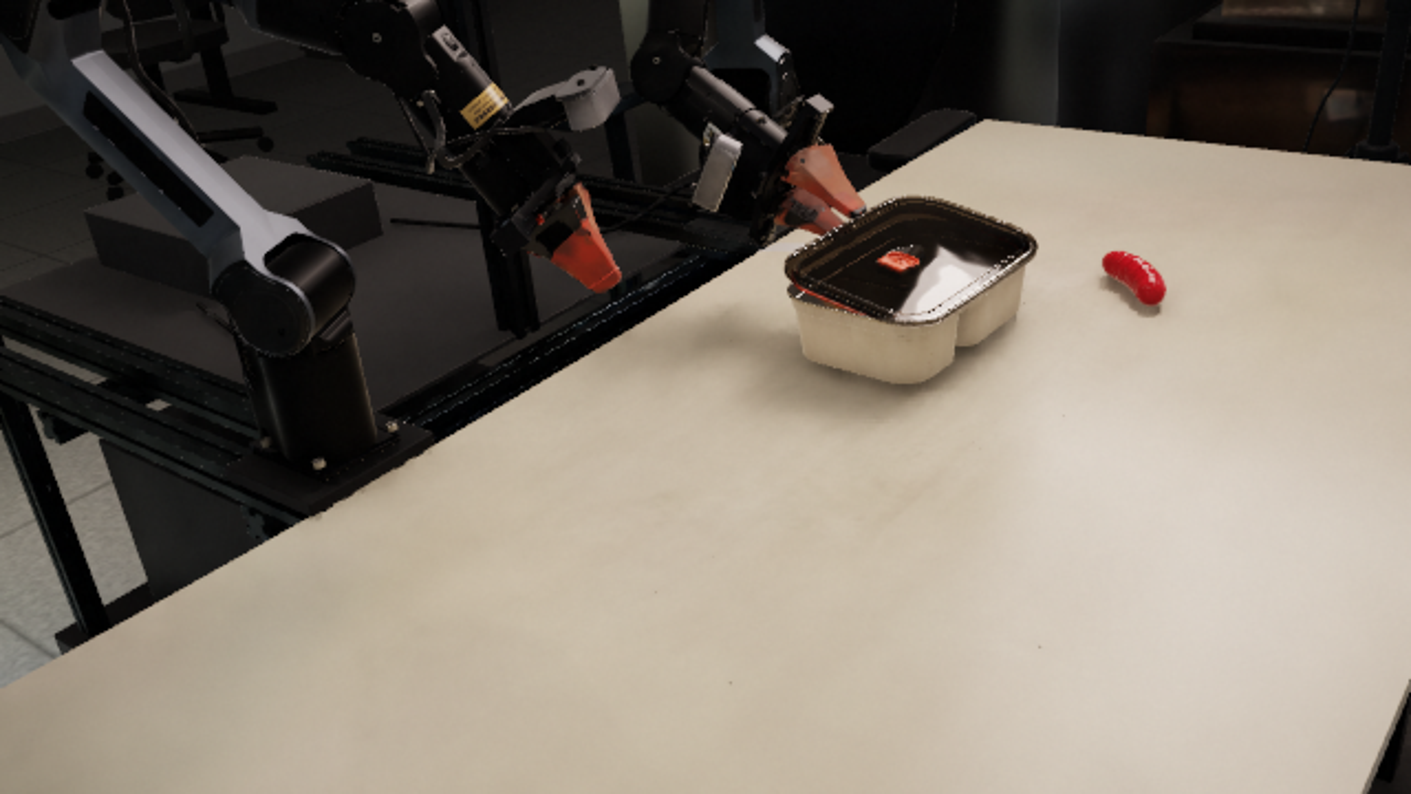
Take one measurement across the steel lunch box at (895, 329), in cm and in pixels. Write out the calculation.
Physical span: about 19.2 cm
Endpoints: (800, 336), (1007, 321)
Span in pixels = sqrt((1007 - 800)^2 + (336 - 321)^2) = 208 px
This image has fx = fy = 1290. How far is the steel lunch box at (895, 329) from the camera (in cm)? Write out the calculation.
Depth = focal length * physical span / span in pixels = 1290 * 19.2 / 208 = 119.1 cm
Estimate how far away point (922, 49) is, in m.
2.311
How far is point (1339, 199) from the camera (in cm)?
135.8
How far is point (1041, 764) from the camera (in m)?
0.685
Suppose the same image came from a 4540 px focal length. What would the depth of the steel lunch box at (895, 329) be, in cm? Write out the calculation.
Depth = focal length * physical span / span in pixels = 4540 * 19.2 / 208 = 419.1 cm
